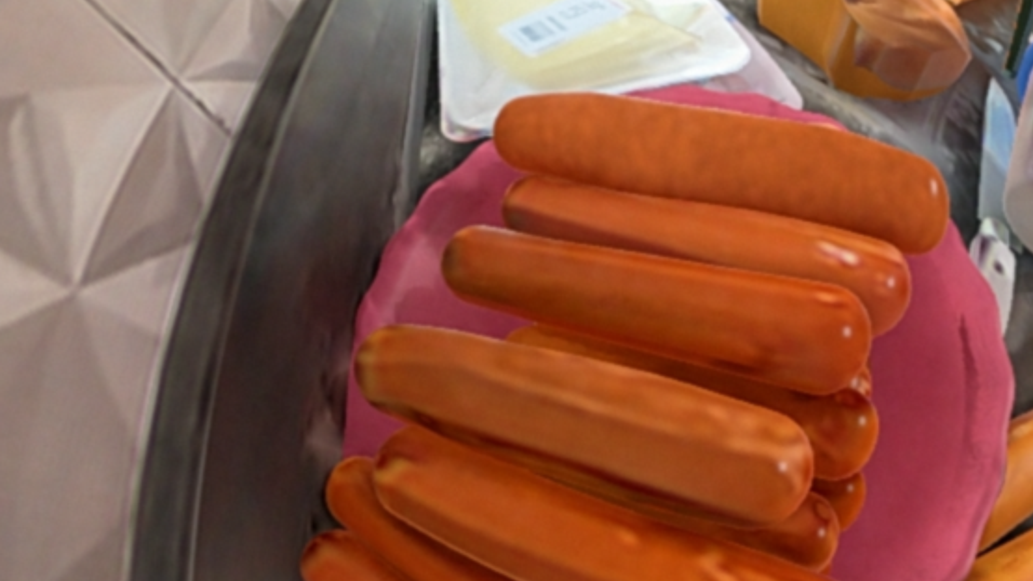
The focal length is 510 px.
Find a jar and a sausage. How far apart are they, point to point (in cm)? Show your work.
Jar: at (1032, 207), depth ≈ 10.5 cm
Sausage: at (523, 421), depth ≈ 10.6 cm
Difference in the image plane ≈ 21.5 cm
Depth difference = 10.6 − 10.5 = 0.1 cm
Distance = √(difference in the image plane² + depth difference²) = √(21.5² + 0.1²) = 21.5 cm
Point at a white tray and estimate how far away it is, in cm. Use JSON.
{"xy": [544, 15], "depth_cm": 22.2}
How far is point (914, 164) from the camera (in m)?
0.087
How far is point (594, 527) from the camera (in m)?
0.098
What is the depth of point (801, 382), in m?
0.093
